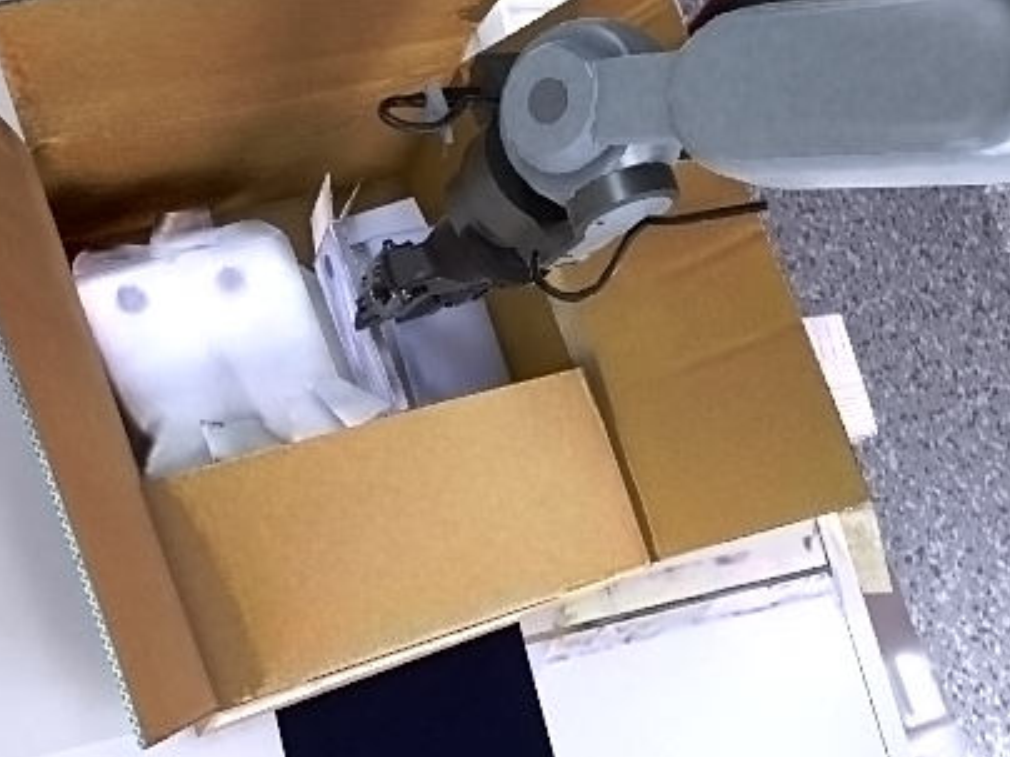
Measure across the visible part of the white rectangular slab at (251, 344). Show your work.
Physical size ≈ 7.7 cm
Endpoints: (212, 358), (317, 321)
Size in pixels = sqrt((317 - 212)^2 + (358 - 321)^2) = 111 px
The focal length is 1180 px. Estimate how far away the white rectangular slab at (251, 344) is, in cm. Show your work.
Distance = focal length * physical size / size in pixels = 1180 * 7.7 / 111 = 81.9 cm
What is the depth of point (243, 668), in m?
0.698
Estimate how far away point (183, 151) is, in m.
0.822
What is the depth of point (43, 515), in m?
0.836
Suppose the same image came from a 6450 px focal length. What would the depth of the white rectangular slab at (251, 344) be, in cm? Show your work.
Distance = focal length * physical size / size in pixels = 6450 * 7.7 / 111 = 447.4 cm
